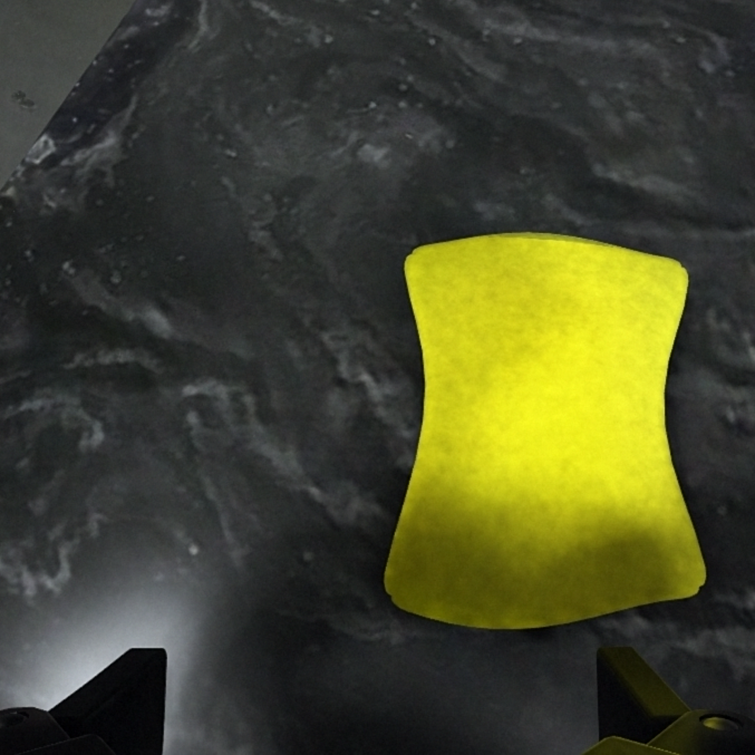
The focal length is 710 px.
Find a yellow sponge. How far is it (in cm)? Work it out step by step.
Location: (565, 412)
Opposite edges: (523, 233), (547, 625)
Apparent span = √((547 - 523)² + (625 - 233)²) = 393 px
True span ≈ 10.0 cm
Depth = focal length · true span / apparent span = 710 · 10.0 / 393 = 18.1 cm
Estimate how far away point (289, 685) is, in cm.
18.4
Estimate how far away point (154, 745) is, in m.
0.14
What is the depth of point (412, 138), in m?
0.24
